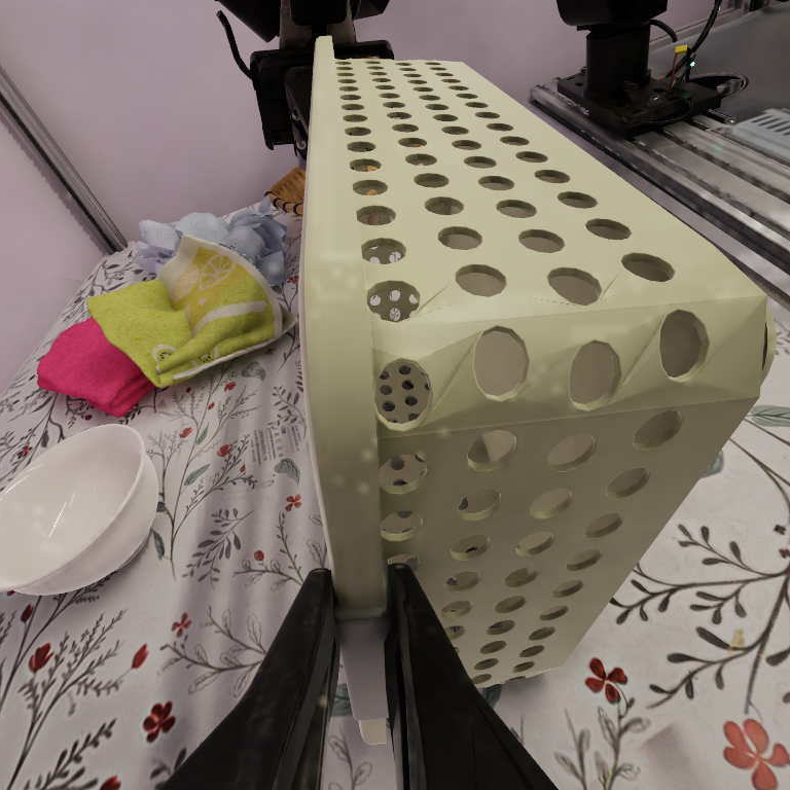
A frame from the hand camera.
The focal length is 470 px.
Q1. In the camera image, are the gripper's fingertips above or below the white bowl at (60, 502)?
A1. below

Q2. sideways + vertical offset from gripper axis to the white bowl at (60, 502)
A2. left 21.1 cm and down 14.8 cm

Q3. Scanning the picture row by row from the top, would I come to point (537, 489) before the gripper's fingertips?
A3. yes

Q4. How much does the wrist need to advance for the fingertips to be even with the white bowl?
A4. 19.4 cm

